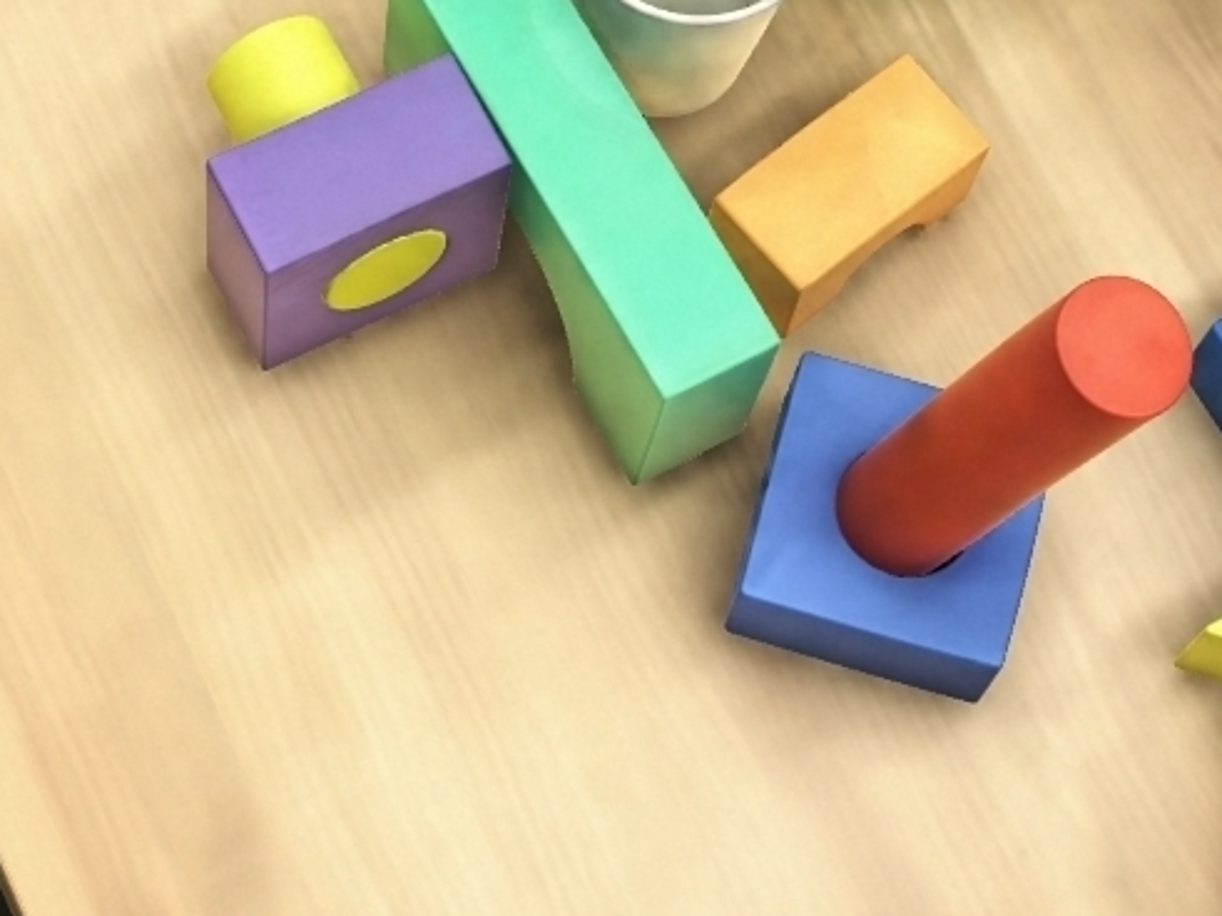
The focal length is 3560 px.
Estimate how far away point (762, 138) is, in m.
1.06
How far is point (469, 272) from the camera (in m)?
1.03
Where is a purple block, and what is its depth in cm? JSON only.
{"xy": [439, 172], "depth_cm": 96.4}
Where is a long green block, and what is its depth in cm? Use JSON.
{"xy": [648, 282], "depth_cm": 96.0}
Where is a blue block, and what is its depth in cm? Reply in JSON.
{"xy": [795, 531], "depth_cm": 98.2}
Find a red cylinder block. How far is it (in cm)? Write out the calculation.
Location: (1029, 429)
Opposite edges: (971, 366), (1052, 485)
Apparent span = √((1052 - 971)² + (485 - 366)²) = 144 px
Real span ≈ 3.7 cm
Depth = focal length · real span / apparent span = 3560 · 3.7 / 144 = 91.5 cm
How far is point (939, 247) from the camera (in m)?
1.06
